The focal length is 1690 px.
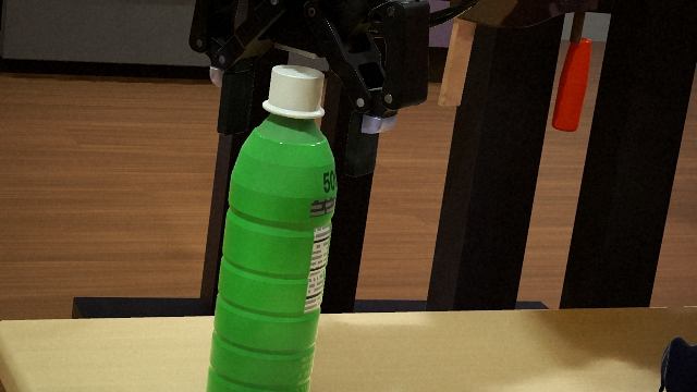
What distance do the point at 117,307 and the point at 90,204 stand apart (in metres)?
0.700

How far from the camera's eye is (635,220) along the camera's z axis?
59.01 inches

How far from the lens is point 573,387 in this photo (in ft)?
3.722

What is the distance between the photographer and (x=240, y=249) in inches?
38.07

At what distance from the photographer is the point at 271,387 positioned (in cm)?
98.5

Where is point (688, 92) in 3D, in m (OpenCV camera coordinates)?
(0.297, -0.091, 1.477)

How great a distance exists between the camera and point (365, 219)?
219.2cm

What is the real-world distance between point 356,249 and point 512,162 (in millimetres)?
778

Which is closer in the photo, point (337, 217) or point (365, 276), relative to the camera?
point (337, 217)

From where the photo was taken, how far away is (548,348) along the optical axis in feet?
3.928

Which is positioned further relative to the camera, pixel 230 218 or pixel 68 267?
pixel 68 267

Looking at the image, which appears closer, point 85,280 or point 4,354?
point 4,354

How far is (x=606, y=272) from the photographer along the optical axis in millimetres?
1505

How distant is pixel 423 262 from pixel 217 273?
68.4 cm

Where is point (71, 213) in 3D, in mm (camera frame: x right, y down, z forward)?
(-452, 29, 2760)

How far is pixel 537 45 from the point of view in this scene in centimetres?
141.4

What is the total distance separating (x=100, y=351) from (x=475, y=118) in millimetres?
473
